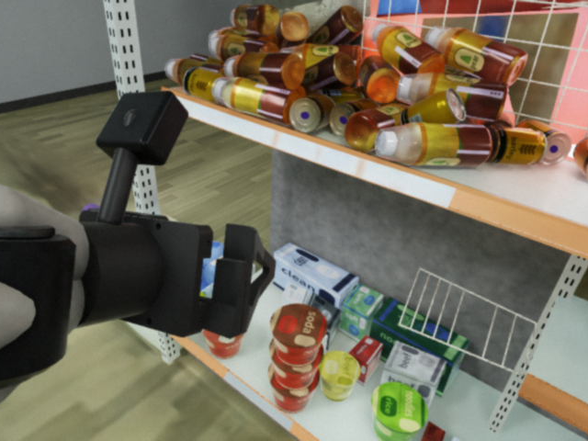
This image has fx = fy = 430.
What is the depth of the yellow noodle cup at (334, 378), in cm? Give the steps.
True size ≈ 13.5 cm
Edges: (326, 396), (347, 353)
Apparent size = √((347 - 326)² + (396 - 353)²) = 48 px
Distance = focal length × true size / apparent size = 430 × 13.5 / 48 = 120.9 cm
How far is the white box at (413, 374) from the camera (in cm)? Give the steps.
True size ≈ 14.9 cm
Edges: (386, 363), (438, 385)
Apparent size = √((438 - 386)² + (385 - 363)²) = 56 px
Distance = focal length × true size / apparent size = 430 × 14.9 / 56 = 114.4 cm
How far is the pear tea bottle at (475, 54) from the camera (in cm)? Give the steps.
True size ≈ 19.1 cm
Edges: (425, 36), (521, 71)
Apparent size = √((521 - 425)² + (71 - 36)²) = 102 px
Distance = focal length × true size / apparent size = 430 × 19.1 / 102 = 80.5 cm
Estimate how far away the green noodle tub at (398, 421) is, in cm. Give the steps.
True size ≈ 14.3 cm
Edges: (372, 411), (427, 411)
Apparent size = 427 - 372 = 55 px
Distance = focal length × true size / apparent size = 430 × 14.3 / 55 = 111.8 cm
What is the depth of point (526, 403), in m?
1.236
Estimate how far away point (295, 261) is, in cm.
152.0
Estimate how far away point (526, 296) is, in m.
1.109
